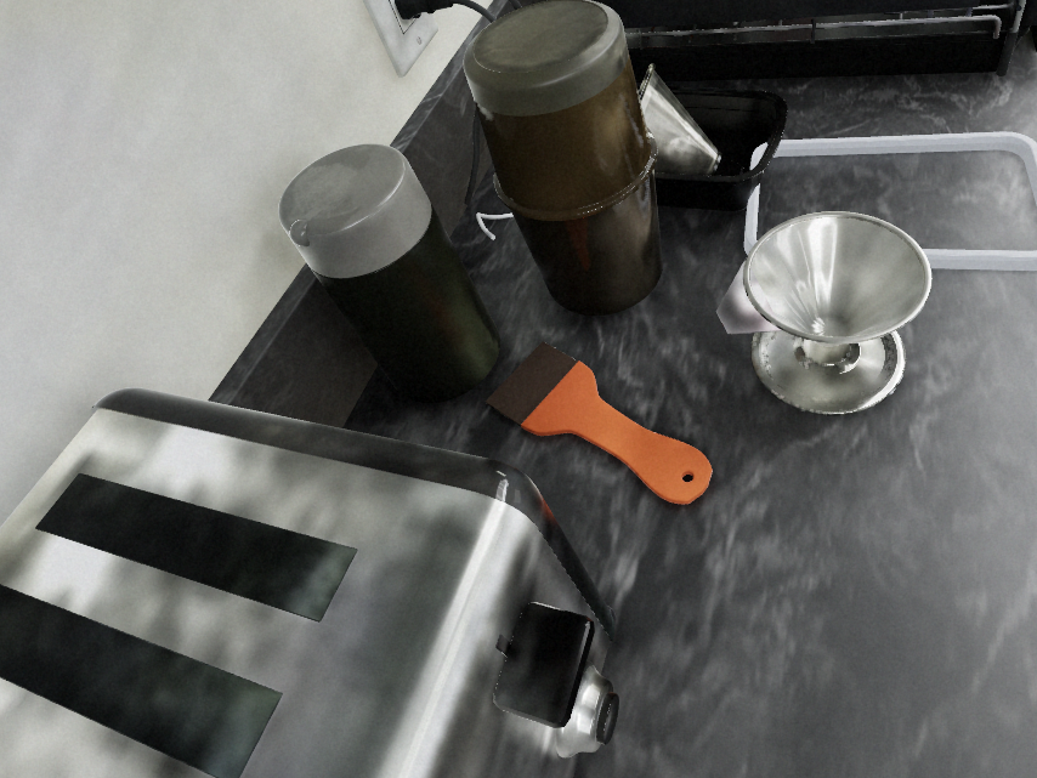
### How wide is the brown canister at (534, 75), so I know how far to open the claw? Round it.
4 inches

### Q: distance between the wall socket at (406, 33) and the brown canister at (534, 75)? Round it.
9 inches

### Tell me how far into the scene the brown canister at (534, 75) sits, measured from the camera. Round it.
15 inches

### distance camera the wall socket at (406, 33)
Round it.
22 inches

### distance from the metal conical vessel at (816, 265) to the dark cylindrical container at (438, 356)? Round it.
10 inches

